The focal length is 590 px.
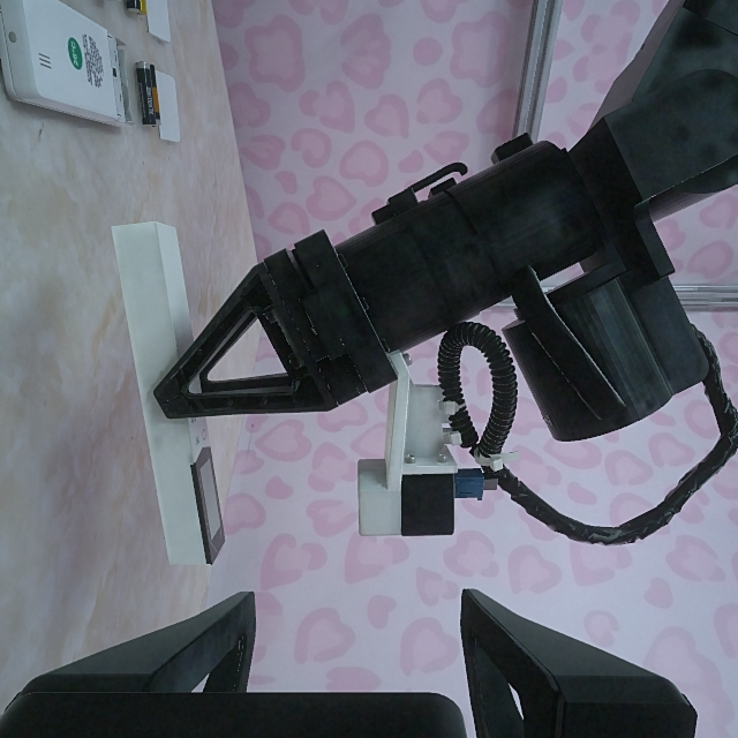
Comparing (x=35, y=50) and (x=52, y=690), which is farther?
(x=35, y=50)

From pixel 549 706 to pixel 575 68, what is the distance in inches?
33.71

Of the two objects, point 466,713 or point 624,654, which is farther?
point 624,654

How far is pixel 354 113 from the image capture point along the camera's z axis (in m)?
0.82

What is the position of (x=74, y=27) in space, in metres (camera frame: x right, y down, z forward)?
(-0.161, -0.187, 0.325)

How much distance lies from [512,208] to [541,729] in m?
0.20

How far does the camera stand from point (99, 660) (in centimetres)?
10.6

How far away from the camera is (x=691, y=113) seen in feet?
0.77

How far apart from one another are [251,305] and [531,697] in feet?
0.64

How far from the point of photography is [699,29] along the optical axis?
239 mm

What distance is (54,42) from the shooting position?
0.30m

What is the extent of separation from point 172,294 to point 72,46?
16.7 centimetres

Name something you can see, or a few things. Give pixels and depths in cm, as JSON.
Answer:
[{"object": "battery", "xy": [144, 105], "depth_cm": 45.0}, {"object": "narrow white remote control", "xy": [177, 446], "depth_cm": 27.1}]

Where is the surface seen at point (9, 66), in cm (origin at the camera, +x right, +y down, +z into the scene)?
(-17.3, -14.6, 28.6)

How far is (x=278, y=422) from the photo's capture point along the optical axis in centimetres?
83.9

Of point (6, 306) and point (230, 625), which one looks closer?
point (230, 625)

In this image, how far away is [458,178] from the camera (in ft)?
2.91

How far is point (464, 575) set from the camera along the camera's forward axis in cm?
68.0
